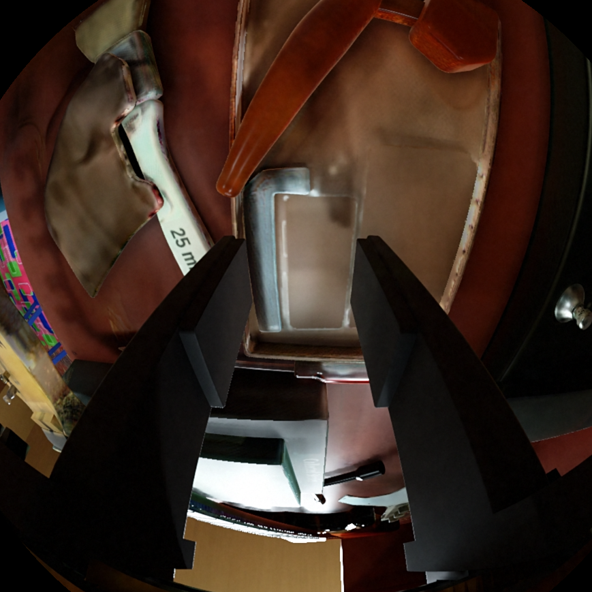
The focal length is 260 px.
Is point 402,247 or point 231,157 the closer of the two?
point 231,157

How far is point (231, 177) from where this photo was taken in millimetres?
69

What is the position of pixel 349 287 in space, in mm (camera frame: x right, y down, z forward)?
(22, -4, 105)

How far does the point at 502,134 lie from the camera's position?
65 millimetres

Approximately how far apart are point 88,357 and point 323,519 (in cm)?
47.5

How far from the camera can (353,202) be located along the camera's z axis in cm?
8.6

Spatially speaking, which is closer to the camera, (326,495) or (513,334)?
(513,334)

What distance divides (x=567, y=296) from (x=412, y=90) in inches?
4.38

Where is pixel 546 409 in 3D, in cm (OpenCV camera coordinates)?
(16.4, 7.3, 9.8)

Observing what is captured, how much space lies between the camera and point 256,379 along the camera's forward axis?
13.1cm

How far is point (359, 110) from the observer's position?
68 millimetres

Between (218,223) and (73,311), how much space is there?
0.414 feet

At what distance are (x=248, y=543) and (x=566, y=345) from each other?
148.3 centimetres

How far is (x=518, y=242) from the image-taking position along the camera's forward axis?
89mm

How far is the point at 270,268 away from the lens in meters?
0.100

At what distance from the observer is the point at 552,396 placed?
91 mm

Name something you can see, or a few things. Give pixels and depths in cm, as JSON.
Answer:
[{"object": "paint brush", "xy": [179, 219], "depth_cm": 8.7}, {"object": "curved white strip", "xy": [397, 499], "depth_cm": 26.3}, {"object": "grey l-shaped bar", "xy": [260, 274], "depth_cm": 10.1}, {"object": "brown rag", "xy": [81, 204], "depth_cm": 8.0}]

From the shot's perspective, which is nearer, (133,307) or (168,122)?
(168,122)
